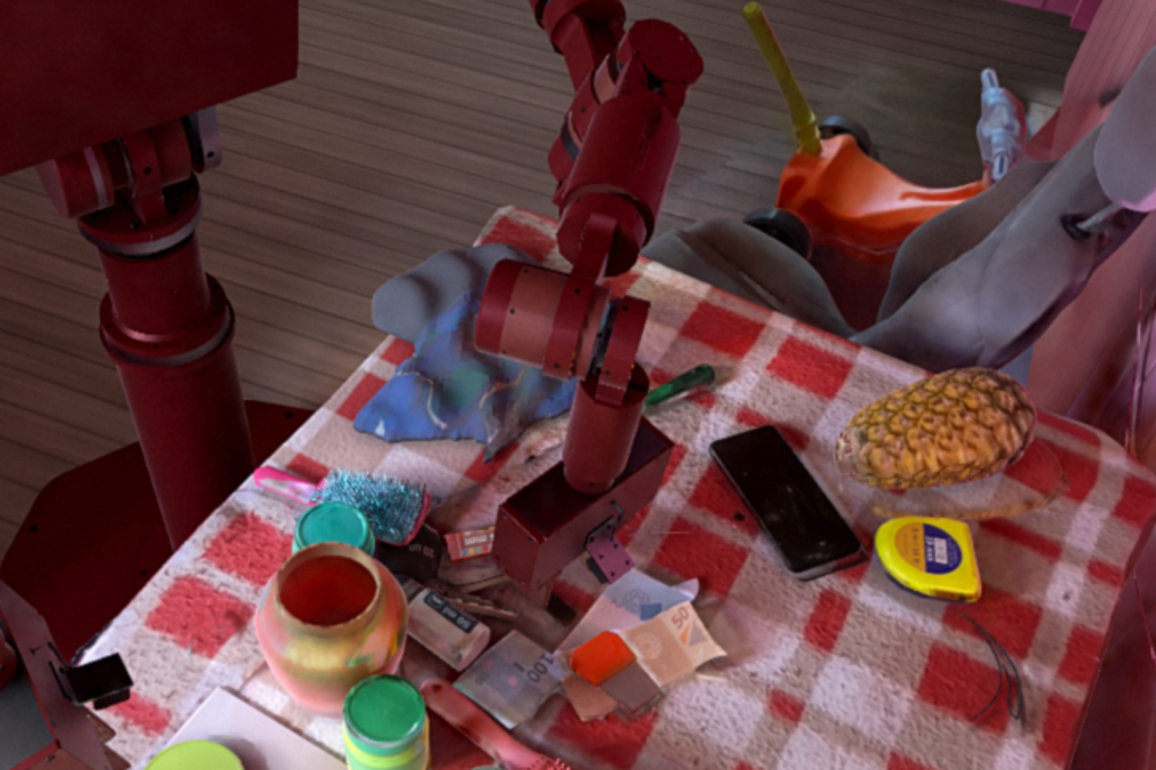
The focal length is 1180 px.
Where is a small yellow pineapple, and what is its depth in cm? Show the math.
Position in the image: (893, 438)
Edge pixels: (835, 460), (1034, 405)
Apparent span = sqrt((1034 - 835)**2 + (460 - 405)**2) = 206 px
True span ~ 18.6 cm
Depth = focal length * true span / apparent span = 1180 * 18.6 / 206 = 106.5 cm
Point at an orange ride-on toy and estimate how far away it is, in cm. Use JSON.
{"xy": [855, 211], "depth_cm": 233.6}
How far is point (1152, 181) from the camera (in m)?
1.257
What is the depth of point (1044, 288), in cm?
135.0
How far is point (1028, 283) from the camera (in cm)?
135.1
